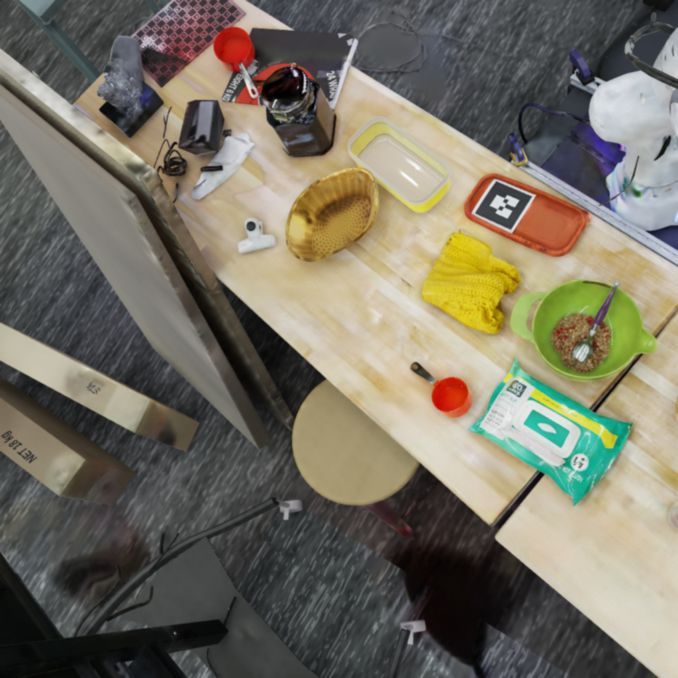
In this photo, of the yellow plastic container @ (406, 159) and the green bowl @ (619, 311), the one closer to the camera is the green bowl.
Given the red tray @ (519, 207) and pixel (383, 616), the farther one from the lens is pixel (383, 616).
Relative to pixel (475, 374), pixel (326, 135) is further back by 0.2 metres.
